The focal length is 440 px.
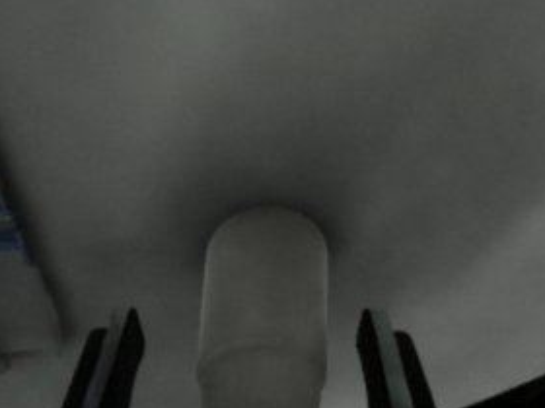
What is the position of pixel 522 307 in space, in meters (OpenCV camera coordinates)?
(0.100, 0.042, 0.173)

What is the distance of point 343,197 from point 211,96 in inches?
2.04

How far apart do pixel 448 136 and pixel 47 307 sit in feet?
0.508

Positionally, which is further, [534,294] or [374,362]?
[534,294]

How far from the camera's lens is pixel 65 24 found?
0.115 m

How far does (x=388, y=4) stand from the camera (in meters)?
0.112

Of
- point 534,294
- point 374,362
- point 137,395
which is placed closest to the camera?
point 374,362

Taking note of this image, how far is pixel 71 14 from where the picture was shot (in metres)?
0.113

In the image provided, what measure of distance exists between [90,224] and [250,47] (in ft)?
0.265

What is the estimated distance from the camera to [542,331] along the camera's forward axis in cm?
18.1

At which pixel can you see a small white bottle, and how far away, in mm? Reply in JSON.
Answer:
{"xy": [255, 296], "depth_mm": 116}

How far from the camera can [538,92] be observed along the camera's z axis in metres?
0.124

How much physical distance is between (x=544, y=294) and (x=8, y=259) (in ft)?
0.654

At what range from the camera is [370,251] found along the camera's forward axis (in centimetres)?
15.7

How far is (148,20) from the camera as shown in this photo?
0.375 ft

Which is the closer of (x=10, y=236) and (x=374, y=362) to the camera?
(x=374, y=362)

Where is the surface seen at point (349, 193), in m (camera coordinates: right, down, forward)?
(0.024, -0.003, 0.143)

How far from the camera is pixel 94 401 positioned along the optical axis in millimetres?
103
